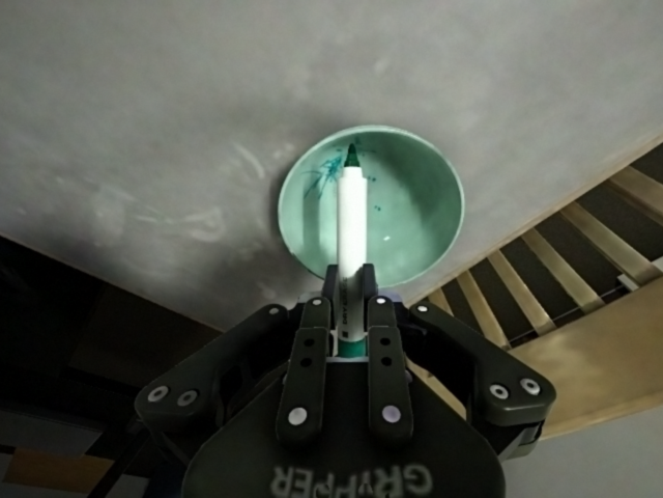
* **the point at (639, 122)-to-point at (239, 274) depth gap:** 145 millimetres
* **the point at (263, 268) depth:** 356 millimetres
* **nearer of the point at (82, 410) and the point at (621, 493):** the point at (82, 410)
